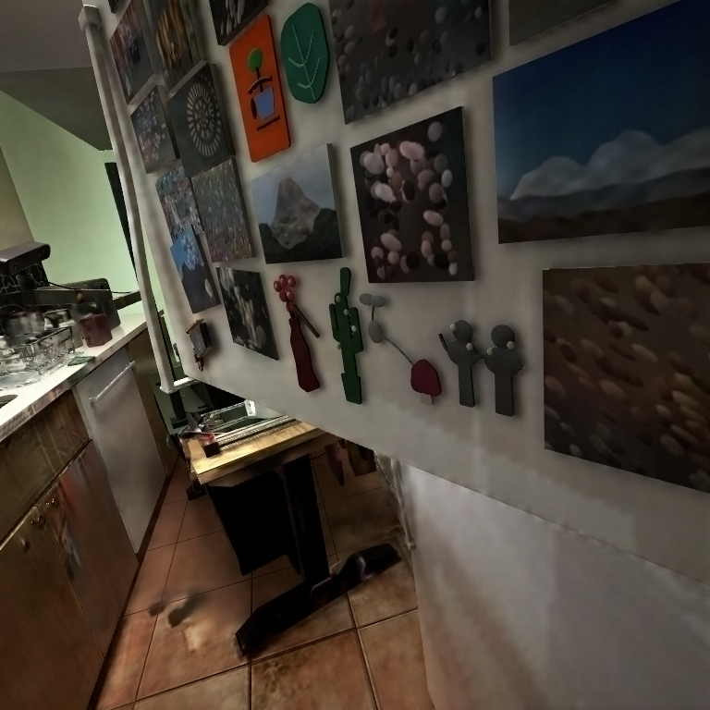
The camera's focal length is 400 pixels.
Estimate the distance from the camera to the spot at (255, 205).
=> Roughly 34.8cm
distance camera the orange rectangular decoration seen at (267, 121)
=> Roughly 30.5cm
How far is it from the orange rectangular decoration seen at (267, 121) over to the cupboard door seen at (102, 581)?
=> Roughly 165.3cm
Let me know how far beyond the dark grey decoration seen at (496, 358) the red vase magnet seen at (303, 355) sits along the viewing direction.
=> Roughly 14.1cm
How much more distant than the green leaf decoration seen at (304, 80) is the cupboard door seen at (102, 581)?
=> Roughly 112.2cm
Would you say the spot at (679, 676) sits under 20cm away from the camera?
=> No
